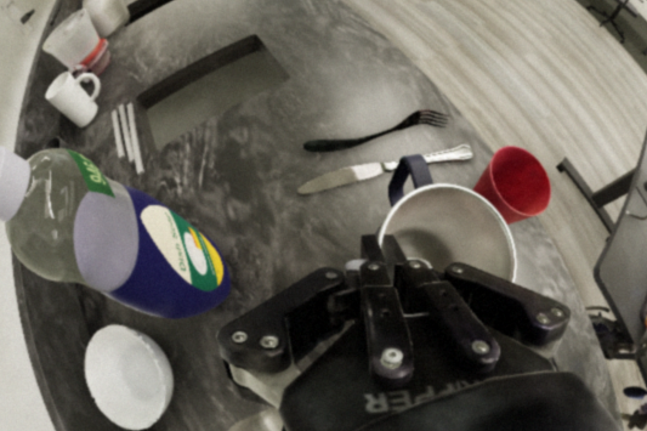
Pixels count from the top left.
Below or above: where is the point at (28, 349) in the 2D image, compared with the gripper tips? below
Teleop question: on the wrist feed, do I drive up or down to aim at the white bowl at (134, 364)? down
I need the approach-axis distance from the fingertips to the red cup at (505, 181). approximately 15.2 cm
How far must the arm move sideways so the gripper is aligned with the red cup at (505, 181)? 18.6 cm to the right
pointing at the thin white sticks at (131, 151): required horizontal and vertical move 30.9 cm to the left; 4.8 cm up
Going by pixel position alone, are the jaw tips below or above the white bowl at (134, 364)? above
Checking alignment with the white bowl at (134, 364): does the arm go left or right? left
